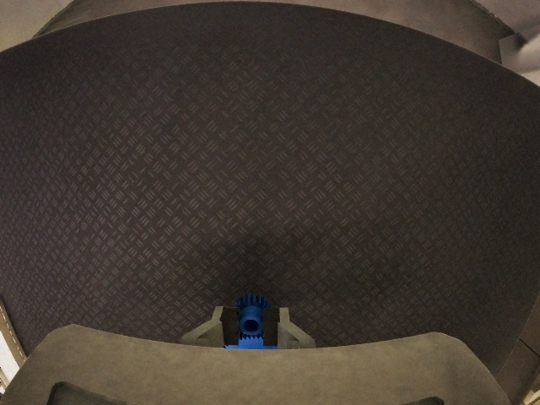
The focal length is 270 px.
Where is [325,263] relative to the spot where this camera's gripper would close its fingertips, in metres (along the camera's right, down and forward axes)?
(0.048, -0.028, 0.020)

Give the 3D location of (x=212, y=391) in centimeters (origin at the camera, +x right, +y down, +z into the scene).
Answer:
(-2.0, 6.7, 7.7)

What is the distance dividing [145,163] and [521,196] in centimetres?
30.7

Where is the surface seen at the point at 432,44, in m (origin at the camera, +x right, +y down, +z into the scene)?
(0.114, -0.111, 0.141)

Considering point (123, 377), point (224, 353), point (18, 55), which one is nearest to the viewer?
point (123, 377)

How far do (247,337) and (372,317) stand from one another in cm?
9.6

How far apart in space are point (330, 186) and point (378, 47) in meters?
0.098

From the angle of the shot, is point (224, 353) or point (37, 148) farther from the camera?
point (37, 148)

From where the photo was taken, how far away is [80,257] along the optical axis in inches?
6.86

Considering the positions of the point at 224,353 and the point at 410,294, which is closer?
the point at 224,353

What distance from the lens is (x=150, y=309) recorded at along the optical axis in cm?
18.2

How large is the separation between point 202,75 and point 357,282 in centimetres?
17.2

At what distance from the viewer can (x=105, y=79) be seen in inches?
5.83

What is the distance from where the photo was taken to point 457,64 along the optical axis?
0.474 ft

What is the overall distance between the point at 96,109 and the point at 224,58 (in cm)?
9.5

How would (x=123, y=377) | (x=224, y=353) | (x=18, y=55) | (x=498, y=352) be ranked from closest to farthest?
(x=123, y=377), (x=224, y=353), (x=18, y=55), (x=498, y=352)

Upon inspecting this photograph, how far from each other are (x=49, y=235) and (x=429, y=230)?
0.985ft

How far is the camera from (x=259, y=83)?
0.496 feet

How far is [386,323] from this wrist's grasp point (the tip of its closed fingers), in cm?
11.2

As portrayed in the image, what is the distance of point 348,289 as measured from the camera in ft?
0.586

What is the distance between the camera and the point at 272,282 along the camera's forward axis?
177 millimetres

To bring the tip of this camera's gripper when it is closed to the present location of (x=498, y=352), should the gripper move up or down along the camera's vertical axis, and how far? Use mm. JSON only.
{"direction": "down", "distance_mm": 111}

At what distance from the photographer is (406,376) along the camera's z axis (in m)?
0.078

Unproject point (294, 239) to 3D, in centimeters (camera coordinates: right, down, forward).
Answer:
(1.5, 2.4, 17.1)

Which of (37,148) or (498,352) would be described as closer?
(37,148)

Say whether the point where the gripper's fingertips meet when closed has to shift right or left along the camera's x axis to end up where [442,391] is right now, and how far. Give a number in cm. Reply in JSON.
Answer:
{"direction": "right", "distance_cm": 7.4}

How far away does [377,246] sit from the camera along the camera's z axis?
0.565 ft
